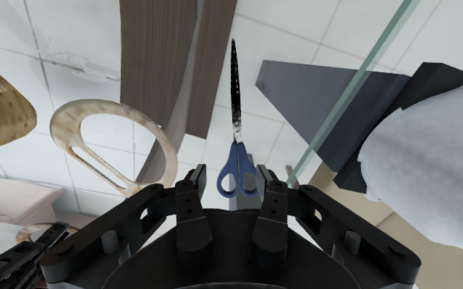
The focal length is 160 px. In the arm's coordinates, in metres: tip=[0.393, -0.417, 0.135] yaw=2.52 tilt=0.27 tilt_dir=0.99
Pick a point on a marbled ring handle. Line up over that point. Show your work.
Marbled ring handle: pixel (69, 122)
Spot straight below the gripper: (230, 141)
Gap right in the image ≈ -0.195 m
Gap up in the image ≈ 0.027 m
Image right, in the arm's axes = (cos(yaw), sin(yaw)) = (cos(2.52), sin(2.52)) = (-0.813, 0.582)
Image up, in the arm's axes = (-sin(yaw), cos(yaw)) = (-0.582, -0.813)
Move = gap right × image right + gap up × image up = -0.195 × (-0.813, 0.582) + 0.027 × (-0.582, -0.813) = (0.143, -0.135) m
New position = tip + move = (0.393, -0.417) + (0.143, -0.135) = (0.536, -0.552) m
Distance to move = √(0.143² + (-0.135)²) = 0.197 m
Already lined up (within 0.02 m)? 0.197 ≥ 0.02, so no
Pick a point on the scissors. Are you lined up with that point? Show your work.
Scissors: pixel (233, 161)
Spot straight below the gripper: (230, 141)
Gap right in the image ≈ 0.004 m
Gap up in the image ≈ -0.026 m
Image right, in the arm's axes = (cos(yaw), sin(yaw)) = (cos(2.52), sin(2.52)) = (-0.813, 0.582)
Image up, in the arm's axes = (-sin(yaw), cos(yaw)) = (-0.582, -0.813)
Move = gap right × image right + gap up × image up = 0.004 × (-0.813, 0.582) + (-0.026) × (-0.582, -0.813) = (0.012, 0.023) m
New position = tip + move = (0.393, -0.417) + (0.012, 0.023) = (0.405, -0.394) m
Distance to move = √(0.012² + 0.023²) = 0.026 m
Lined up (within 0.02 m)? 0.026 ≥ 0.02, so no
